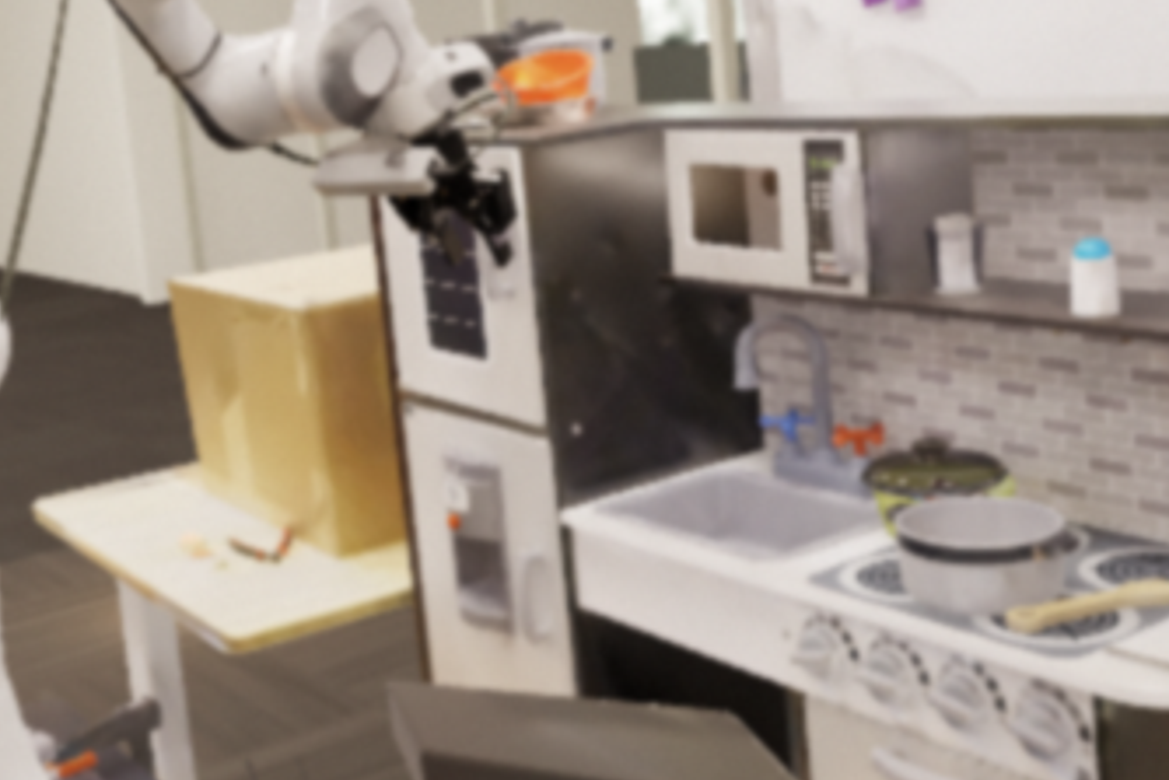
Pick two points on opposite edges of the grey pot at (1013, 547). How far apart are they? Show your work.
Real span ≈ 12.1 cm
Edges: (900, 556), (1067, 556)
Span in pixels = 1067 - 900 = 167 px
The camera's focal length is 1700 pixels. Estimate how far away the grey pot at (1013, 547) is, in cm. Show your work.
Depth = focal length * real span / span in pixels = 1700 * 12.1 / 167 = 123.2 cm
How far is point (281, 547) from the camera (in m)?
2.178
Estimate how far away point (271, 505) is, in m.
2.303
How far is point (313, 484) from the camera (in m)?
2.164
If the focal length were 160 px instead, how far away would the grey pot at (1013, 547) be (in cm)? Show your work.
Depth = focal length * real span / span in pixels = 160 * 12.1 / 167 = 11.6 cm
